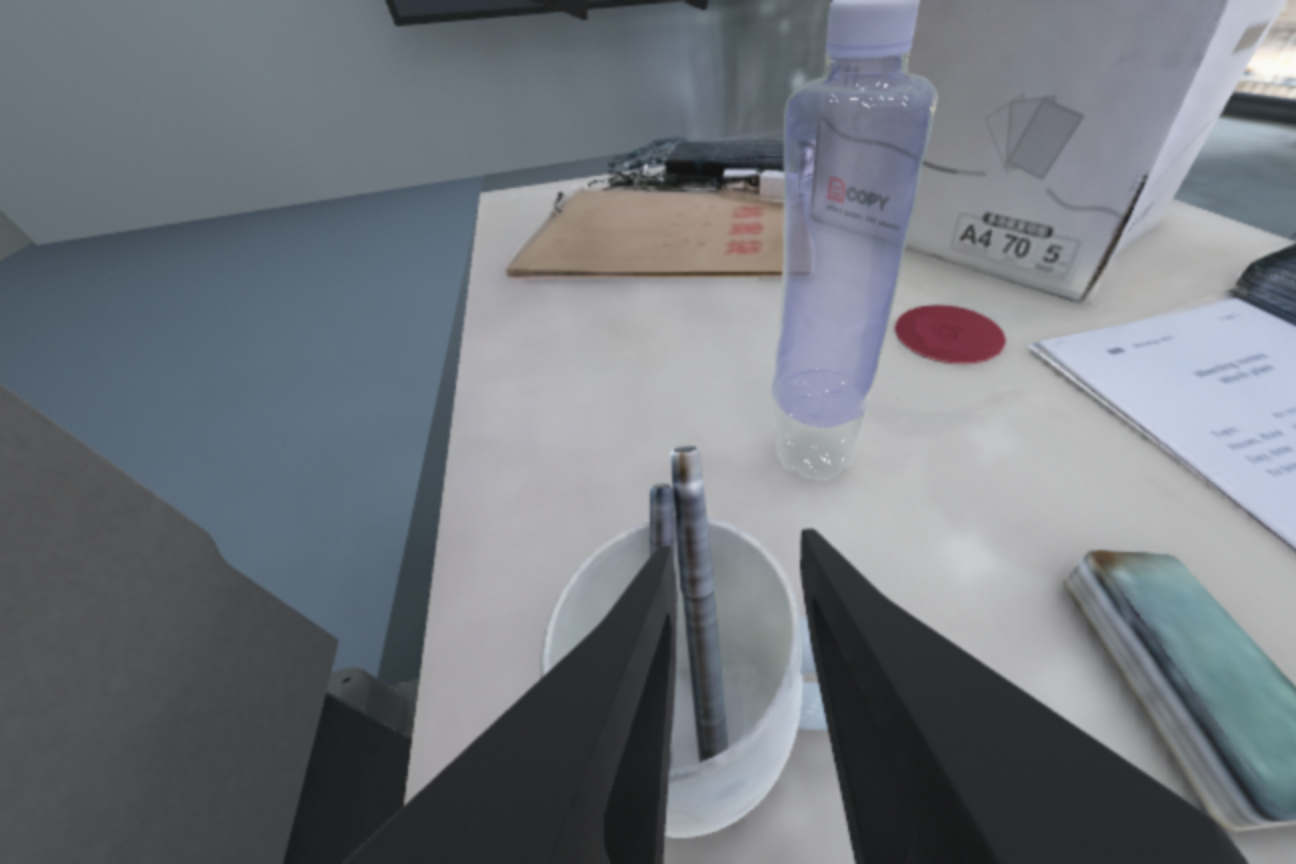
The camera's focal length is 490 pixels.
The width across the lavender water bottle at (879, 113) works out to 54mm.
Along its longest axis, the lavender water bottle at (879, 113) measures 206mm.
The segment joining the lavender water bottle at (879, 113) and the brown paper envelope at (611, 227) has a length of 520mm.
The dark slim rod at (703, 629) is at a depth of 177mm.
Comparing the red round coaster and the lavender water bottle at (879, 113), the smaller distance from the camera belongs to the lavender water bottle.
